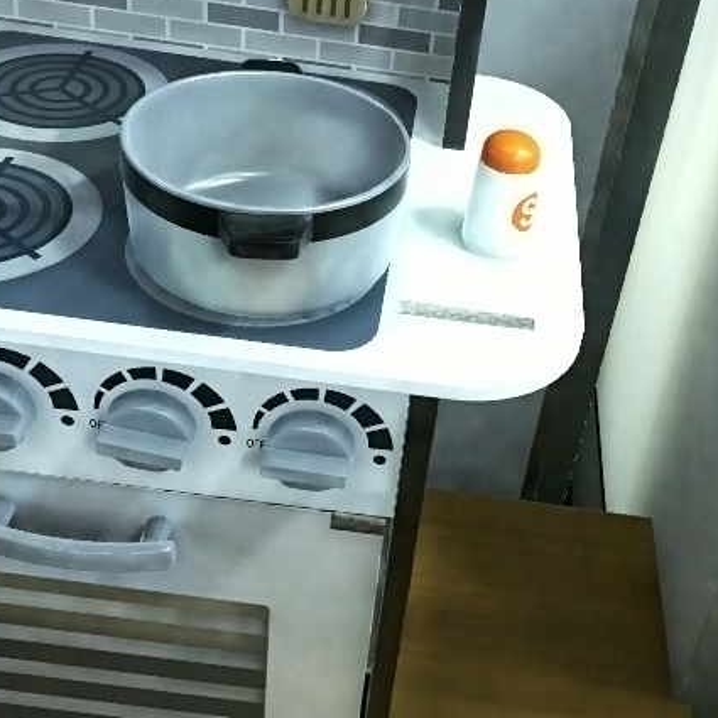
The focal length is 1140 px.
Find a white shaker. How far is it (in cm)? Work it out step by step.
Position in the image: (511, 169)
Endpoints: (492, 256), (517, 130)
Size in the image = √((517 − 492)² + (256 − 130)²) = 128 px
Physical size ≈ 6.1 cm
Depth = focal length × physical size ÷ size in the image = 1140 × 6.1 ÷ 128 = 54.3 cm
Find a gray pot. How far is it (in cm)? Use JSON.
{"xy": [321, 173], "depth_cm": 56.8}
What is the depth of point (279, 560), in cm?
56.5
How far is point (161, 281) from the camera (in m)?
0.487
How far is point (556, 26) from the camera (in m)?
0.925
